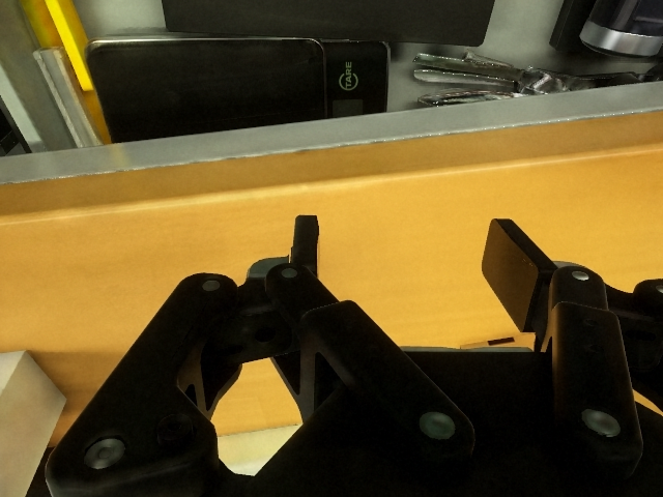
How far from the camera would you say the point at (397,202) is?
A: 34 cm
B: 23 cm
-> B
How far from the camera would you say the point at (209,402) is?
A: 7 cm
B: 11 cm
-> B
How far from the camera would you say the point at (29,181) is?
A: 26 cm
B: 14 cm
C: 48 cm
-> A
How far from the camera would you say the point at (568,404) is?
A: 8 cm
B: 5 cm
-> A
